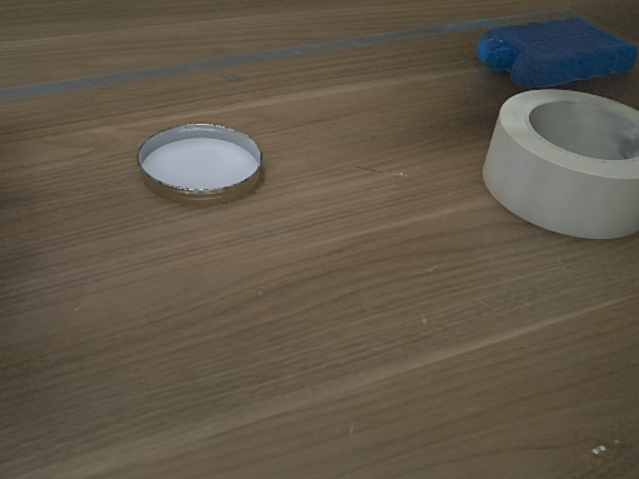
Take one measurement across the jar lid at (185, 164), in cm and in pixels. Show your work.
Real span: about 8.7 cm
Edges: (137, 164), (261, 164)
Apparent span = 261 - 137 = 124 px
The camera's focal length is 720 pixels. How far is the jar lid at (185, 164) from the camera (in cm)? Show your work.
Distance = focal length * real span / apparent span = 720 * 8.7 / 124 = 50.5 cm
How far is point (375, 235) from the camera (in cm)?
46.2
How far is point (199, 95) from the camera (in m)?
0.597
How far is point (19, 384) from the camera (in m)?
0.352
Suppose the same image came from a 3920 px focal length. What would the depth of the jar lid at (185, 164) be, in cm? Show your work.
Distance = focal length * real span / apparent span = 3920 * 8.7 / 124 = 275.0 cm
